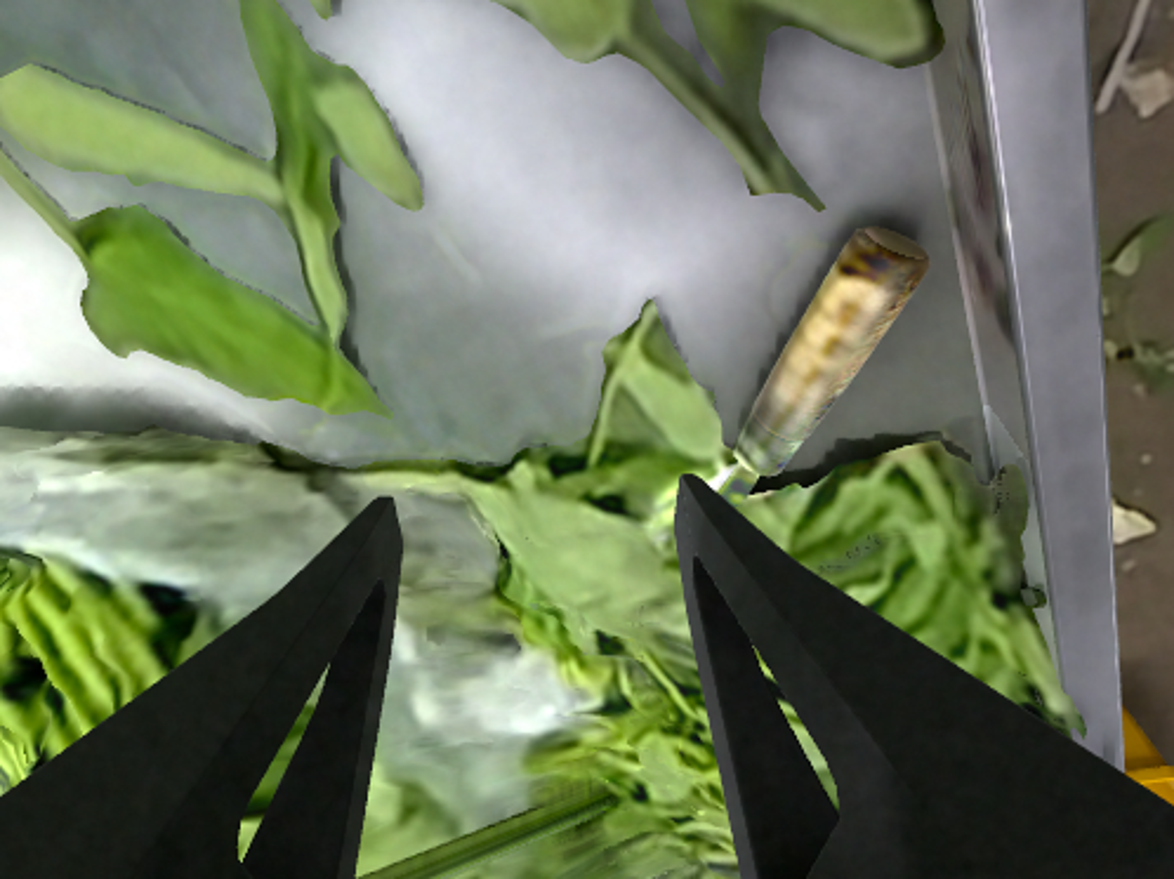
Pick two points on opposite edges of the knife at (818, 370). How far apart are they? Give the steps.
Actual span ≈ 2.5 cm
Opposite edges: (785, 348), (845, 388)
Apparent span = √((845 − 785)² + (388 − 348)²) = 72 px
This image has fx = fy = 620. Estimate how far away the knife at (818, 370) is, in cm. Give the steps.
Distance = focal length × actual span / apparent span = 620 × 2.5 / 72 = 21.5 cm
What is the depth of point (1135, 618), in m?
1.389
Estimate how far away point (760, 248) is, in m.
0.218
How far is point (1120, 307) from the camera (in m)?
0.979
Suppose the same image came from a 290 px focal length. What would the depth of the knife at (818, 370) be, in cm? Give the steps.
Distance = focal length × actual span / apparent span = 290 × 2.5 / 72 = 10.1 cm
